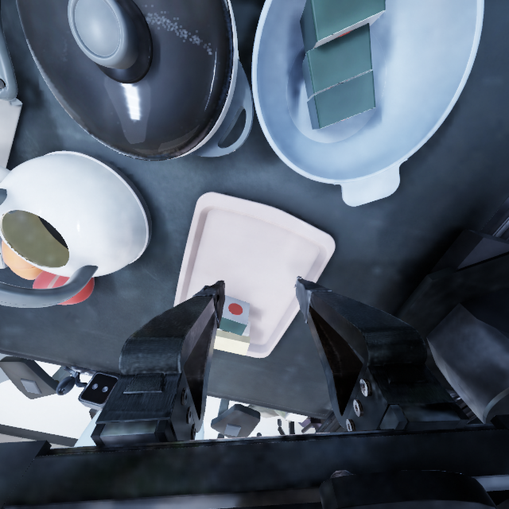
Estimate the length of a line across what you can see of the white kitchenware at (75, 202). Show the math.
Real span: about 12.5 cm
Edge pixels: (75, 152), (75, 295)
Span in pixels = 295 - 152 = 143 px
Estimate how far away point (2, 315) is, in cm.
33.2
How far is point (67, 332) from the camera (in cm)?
34.1
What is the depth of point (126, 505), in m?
0.05
